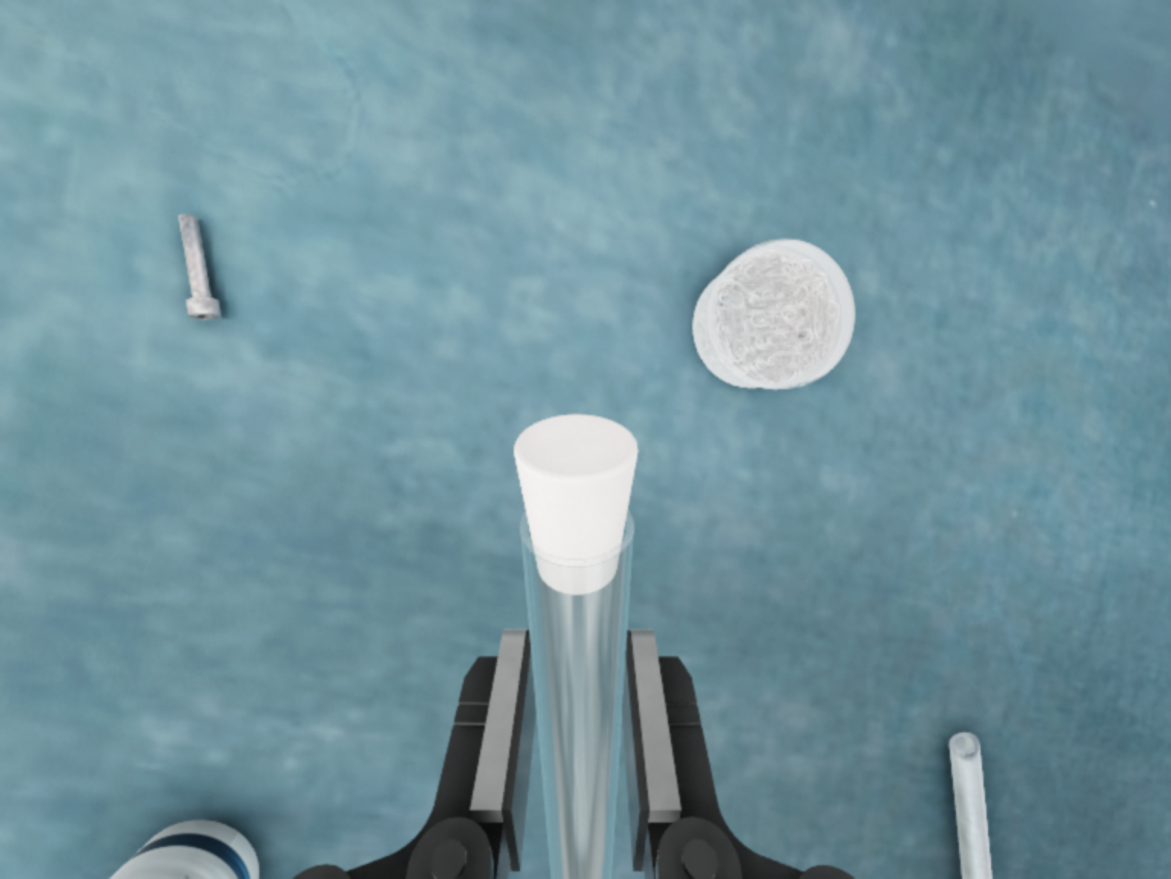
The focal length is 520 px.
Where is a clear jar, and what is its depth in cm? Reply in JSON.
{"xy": [700, 325], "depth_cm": 23.5}
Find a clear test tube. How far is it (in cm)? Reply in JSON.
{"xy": [589, 614], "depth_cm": 9.0}
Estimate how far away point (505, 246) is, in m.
0.237
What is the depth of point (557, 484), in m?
0.075
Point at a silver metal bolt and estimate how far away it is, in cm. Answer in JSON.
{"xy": [206, 307], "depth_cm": 21.4}
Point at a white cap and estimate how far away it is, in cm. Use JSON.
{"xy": [599, 473], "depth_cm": 7.6}
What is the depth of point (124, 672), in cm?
22.6
